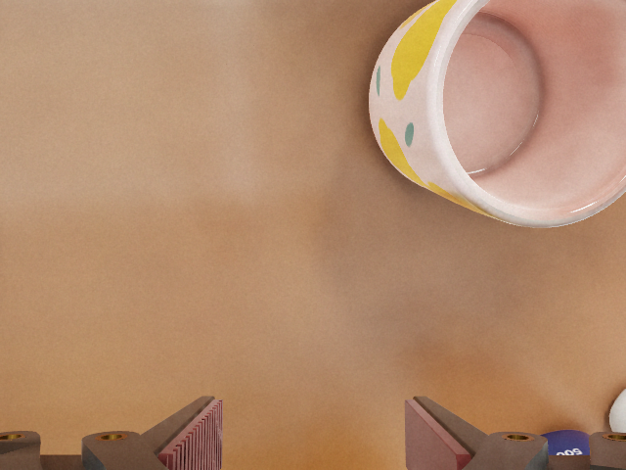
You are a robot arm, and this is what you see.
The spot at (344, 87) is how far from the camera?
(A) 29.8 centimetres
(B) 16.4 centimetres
A
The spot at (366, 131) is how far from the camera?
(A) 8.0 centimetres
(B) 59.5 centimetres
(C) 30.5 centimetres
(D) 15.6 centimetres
C
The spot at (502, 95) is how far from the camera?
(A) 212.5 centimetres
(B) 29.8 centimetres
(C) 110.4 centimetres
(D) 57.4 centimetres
B
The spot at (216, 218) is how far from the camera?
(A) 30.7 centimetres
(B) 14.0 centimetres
A
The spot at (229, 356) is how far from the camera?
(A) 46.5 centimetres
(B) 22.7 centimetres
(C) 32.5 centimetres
C
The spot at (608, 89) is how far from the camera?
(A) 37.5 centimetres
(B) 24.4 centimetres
B
